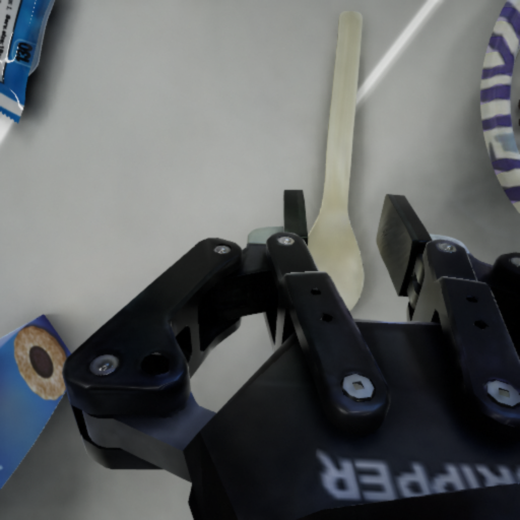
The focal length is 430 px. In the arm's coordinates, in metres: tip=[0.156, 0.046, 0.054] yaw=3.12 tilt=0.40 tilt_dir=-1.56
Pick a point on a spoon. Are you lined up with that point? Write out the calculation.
Spoon: pixel (336, 245)
Going straight down, the gripper lands at: (324, 209)
Gap right in the image ~ 0.007 m
Gap up in the image ~ -0.018 m
Image right, in the arm's axes = (cos(yaw), sin(yaw)) = (cos(3.12), sin(3.12)) = (-1.000, 0.022)
Image up, in the arm's axes = (-sin(yaw), cos(yaw)) = (-0.022, -1.000)
Move = gap right * image right + gap up * image up = 0.007 * (-1.000, 0.022) + (-0.018) * (-0.022, -1.000) = (-0.007, 0.018) m
New position = tip + move = (0.156, 0.046) + (-0.007, 0.018) = (0.149, 0.064) m
Length of the move = sqrt((-0.007)**2 + 0.018**2) = 0.019 m
Lined up (within 0.02 m)? 0.019 < 0.02, so yes
